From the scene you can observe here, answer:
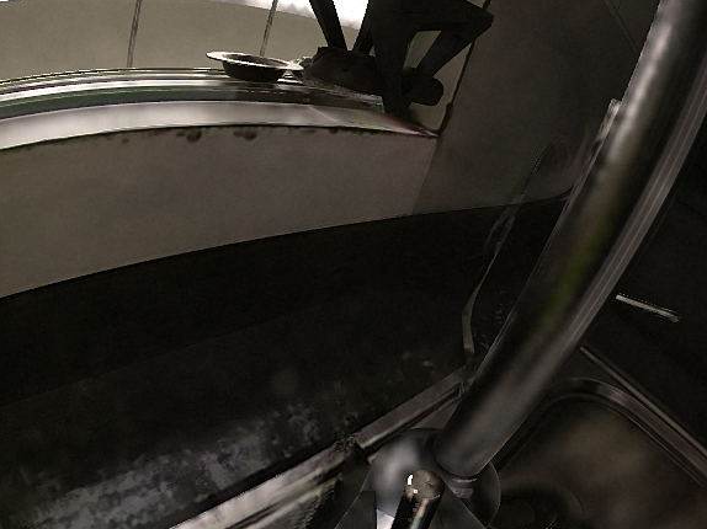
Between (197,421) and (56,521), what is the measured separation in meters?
0.102

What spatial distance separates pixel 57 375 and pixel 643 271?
0.590 m

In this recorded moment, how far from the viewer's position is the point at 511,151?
382 millimetres

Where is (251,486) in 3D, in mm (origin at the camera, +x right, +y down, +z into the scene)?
(-55, 113, 177)

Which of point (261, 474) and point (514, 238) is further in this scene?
point (514, 238)

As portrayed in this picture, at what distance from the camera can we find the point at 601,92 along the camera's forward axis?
454 millimetres

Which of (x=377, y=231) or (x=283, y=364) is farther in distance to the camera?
(x=377, y=231)

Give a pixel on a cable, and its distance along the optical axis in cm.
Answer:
(467, 337), 28.7 cm

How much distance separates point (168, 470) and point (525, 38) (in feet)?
1.342

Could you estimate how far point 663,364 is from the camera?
0.368 metres

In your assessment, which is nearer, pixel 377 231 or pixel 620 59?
pixel 377 231

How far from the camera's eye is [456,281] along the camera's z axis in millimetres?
407

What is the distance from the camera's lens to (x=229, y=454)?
0.189 meters

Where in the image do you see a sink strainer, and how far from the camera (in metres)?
(265, 73), 0.257 metres

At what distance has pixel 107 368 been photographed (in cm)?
20.7

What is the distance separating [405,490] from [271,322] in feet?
0.792

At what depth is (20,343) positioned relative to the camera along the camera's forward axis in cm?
15.7

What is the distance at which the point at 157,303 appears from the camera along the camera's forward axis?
0.694 feet

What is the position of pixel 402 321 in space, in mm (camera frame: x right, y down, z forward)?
(41, 48, 326)
